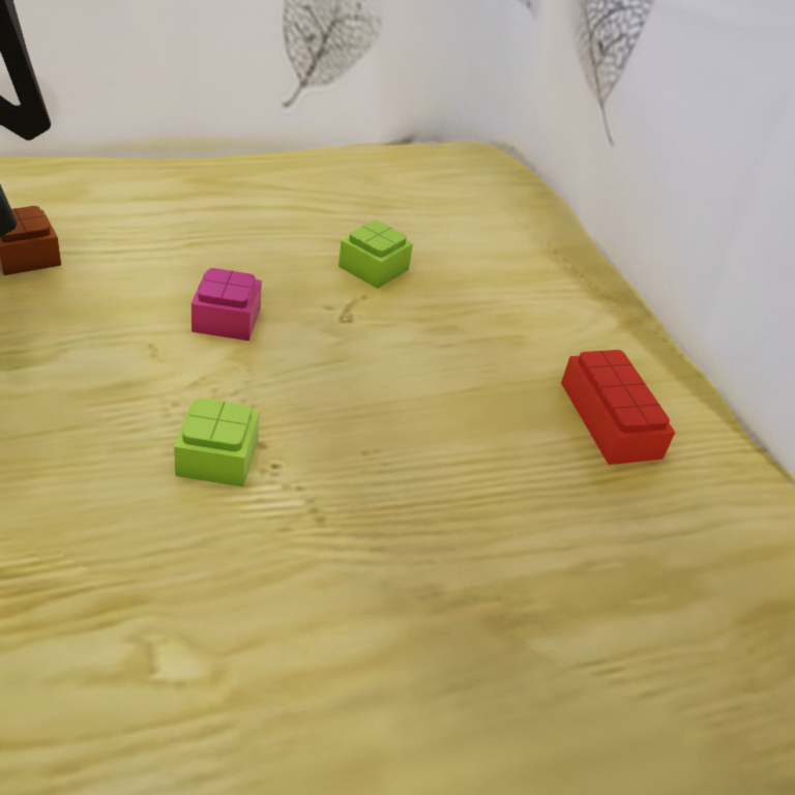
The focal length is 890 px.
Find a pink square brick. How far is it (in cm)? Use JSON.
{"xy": [231, 295], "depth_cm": 47.7}
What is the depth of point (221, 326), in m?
0.484
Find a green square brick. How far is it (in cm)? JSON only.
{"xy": [207, 455], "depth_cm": 39.8}
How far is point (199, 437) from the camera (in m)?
0.395
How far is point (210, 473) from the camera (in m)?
0.405
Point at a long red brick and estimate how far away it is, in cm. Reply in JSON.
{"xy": [613, 394], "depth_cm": 45.6}
